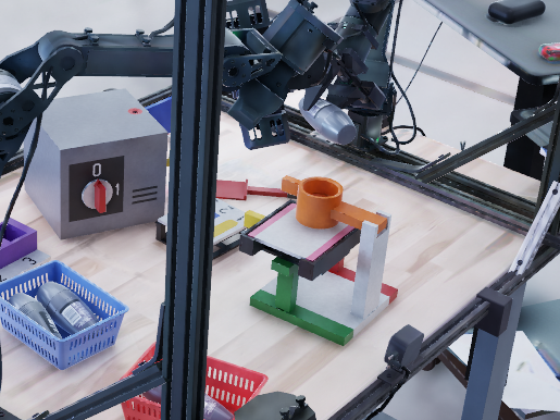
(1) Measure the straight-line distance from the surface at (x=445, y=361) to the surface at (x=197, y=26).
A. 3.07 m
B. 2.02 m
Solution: B
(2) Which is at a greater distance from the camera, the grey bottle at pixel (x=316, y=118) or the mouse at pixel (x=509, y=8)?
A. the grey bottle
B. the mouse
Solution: B
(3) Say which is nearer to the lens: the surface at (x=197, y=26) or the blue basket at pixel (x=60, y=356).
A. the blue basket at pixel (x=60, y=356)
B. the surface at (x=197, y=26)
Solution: B
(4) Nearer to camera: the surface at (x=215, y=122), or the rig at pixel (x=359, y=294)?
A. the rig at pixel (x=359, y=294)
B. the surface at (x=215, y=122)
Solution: B
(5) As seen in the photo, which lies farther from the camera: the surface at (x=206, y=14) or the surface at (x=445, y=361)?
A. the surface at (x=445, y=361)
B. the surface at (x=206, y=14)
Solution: A
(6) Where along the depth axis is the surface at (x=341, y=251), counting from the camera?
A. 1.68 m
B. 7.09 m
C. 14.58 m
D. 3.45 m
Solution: A
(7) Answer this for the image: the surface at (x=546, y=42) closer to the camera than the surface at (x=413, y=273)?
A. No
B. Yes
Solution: A
